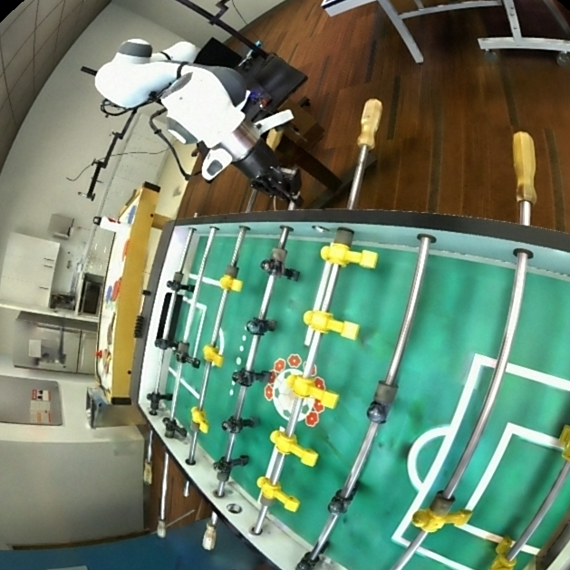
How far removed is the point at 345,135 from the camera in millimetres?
1630

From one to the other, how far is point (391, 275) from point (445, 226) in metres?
0.168

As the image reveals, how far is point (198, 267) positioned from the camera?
963 millimetres

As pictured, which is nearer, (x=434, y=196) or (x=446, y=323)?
(x=446, y=323)

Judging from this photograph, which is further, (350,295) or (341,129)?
(341,129)

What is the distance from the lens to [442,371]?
38.8 centimetres

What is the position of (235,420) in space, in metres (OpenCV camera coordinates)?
(-0.112, 0.297, 0.564)

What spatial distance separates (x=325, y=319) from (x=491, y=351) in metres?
0.280

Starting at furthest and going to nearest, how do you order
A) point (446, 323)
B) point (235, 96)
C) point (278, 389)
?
point (278, 389) → point (235, 96) → point (446, 323)

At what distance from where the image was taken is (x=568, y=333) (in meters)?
0.258

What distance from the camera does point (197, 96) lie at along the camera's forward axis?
0.359m

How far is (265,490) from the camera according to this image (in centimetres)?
45.4

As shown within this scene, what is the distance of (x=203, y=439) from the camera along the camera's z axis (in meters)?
0.764

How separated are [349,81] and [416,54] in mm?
594

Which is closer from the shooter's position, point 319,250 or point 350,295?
point 350,295

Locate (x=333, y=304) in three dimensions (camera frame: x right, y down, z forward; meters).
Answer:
(0.099, 0.040, 0.560)

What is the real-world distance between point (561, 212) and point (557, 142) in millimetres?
387

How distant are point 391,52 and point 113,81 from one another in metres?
2.044

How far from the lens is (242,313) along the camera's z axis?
747 mm

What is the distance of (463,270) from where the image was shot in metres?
0.400

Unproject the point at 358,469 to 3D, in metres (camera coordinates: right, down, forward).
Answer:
(0.114, 0.286, 0.360)

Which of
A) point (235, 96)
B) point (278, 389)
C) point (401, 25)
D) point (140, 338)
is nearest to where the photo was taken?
point (235, 96)

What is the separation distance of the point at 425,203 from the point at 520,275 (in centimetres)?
106.9
